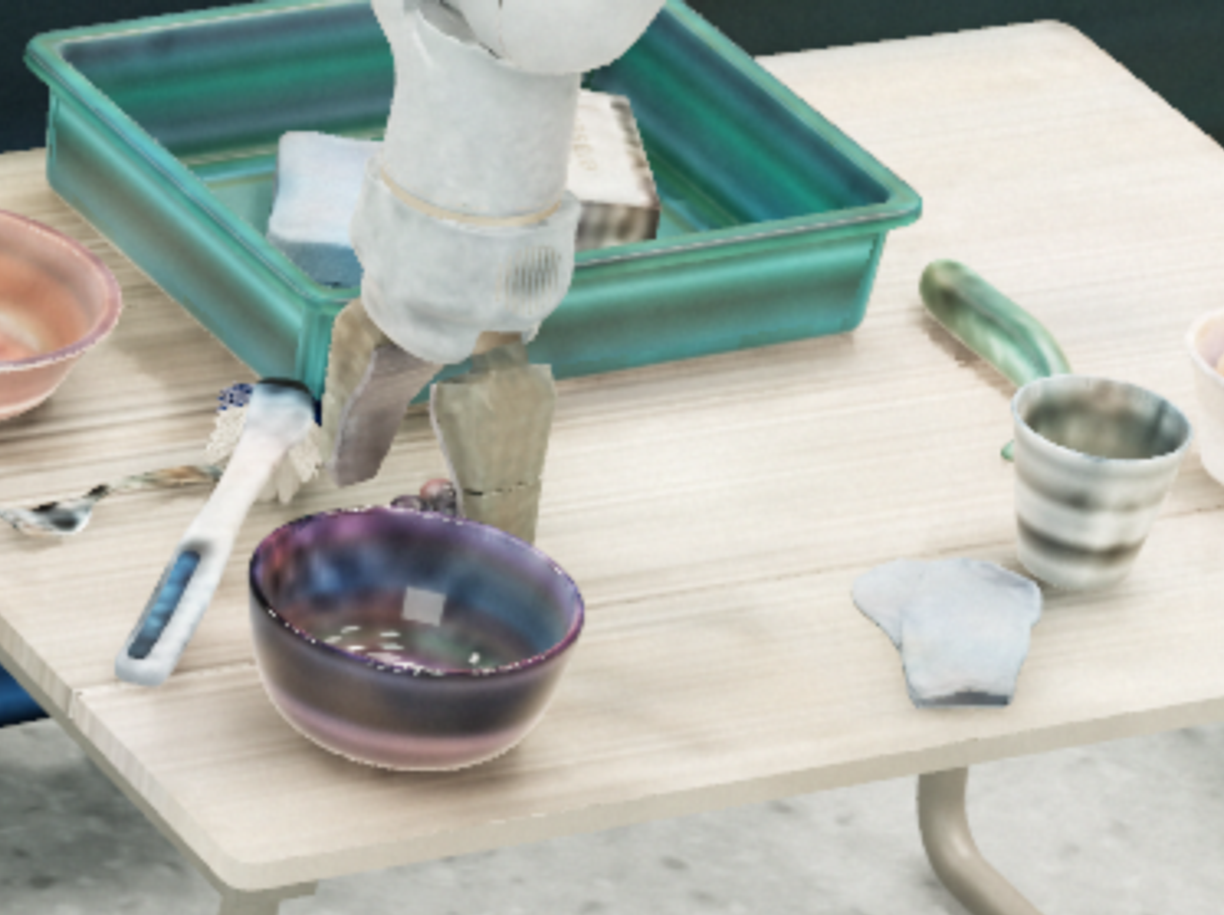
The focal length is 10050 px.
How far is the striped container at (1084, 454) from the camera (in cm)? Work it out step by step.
Physical size ≈ 9.4 cm
Edges: (1102, 377), (1102, 589)
Size in pixels = 589 - 377 = 212 px
Depth = focal length * physical size / size in pixels = 10050 * 9.4 / 212 = 445.6 cm
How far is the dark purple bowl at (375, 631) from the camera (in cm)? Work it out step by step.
Physical size ≈ 13.4 cm
Edges: (252, 637), (580, 637)
Size in pixels = 580 - 252 = 328 px
Depth = focal length * physical size / size in pixels = 10050 * 13.4 / 328 = 410.6 cm
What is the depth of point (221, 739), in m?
4.15
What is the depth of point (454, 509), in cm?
427.6
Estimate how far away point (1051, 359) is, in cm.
448.0
